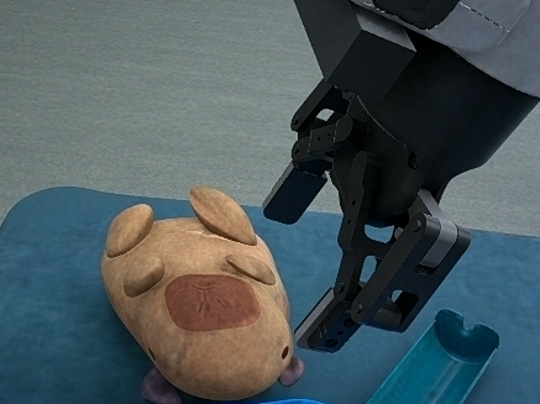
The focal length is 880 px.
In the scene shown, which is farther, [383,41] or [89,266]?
[89,266]

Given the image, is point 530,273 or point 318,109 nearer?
point 318,109

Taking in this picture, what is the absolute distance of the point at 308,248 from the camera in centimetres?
90.8

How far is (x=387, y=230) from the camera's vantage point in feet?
3.142

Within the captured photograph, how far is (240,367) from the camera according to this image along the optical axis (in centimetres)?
63.5

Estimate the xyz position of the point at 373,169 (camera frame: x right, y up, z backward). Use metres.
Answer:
(0.047, 0.015, -0.402)

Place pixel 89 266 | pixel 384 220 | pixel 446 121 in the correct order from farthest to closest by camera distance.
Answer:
pixel 89 266
pixel 384 220
pixel 446 121

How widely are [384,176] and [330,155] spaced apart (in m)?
0.062

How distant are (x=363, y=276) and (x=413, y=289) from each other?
0.500 meters

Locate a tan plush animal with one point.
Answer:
(219, 284)

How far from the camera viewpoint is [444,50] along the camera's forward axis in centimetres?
35.6

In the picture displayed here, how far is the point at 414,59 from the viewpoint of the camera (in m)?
0.364

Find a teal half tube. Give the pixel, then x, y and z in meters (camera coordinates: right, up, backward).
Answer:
(435, 358), at (0.144, -0.137, -0.776)

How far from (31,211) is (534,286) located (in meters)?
0.519

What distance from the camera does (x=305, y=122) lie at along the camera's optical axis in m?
0.480

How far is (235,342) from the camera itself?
24.98 inches

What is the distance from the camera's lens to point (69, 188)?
94.9cm

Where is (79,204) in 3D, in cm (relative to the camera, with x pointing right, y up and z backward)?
(-20.1, -0.3, -92.5)

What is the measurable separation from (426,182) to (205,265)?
0.338 metres
